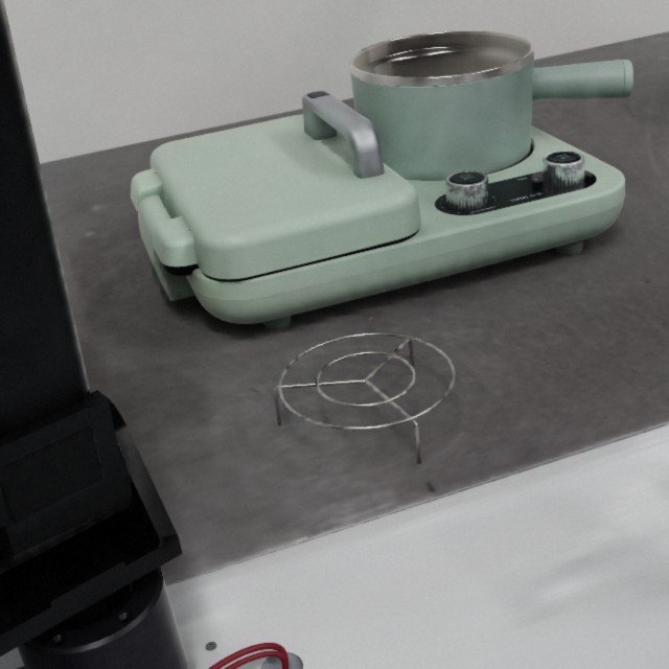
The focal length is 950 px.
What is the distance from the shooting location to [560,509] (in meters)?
0.508

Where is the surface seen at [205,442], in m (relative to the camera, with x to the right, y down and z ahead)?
(-0.081, 0.068, 0.602)

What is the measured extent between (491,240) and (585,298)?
8.2 cm

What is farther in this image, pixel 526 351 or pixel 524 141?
pixel 524 141

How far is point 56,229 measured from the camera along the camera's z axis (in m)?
0.945

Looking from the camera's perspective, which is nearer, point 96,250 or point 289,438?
point 289,438

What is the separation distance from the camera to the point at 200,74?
116.9 centimetres

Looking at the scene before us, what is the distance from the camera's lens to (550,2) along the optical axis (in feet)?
4.253

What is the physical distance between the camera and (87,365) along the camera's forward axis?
702mm

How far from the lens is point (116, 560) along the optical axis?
0.362m

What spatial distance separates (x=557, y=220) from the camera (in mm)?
733

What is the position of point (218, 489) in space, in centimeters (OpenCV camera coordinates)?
(-6.8, 9.1, 55.9)

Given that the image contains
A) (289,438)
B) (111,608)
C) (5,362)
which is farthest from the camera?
(289,438)

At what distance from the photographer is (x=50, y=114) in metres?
1.126

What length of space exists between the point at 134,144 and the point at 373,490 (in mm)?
745

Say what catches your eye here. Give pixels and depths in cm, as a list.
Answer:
- wire steaming rack (382, 365): 60.4 cm
- green breakfast machine (205, 203): 71.4 cm

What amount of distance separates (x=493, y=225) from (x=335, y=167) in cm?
13.3

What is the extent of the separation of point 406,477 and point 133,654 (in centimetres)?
22.5
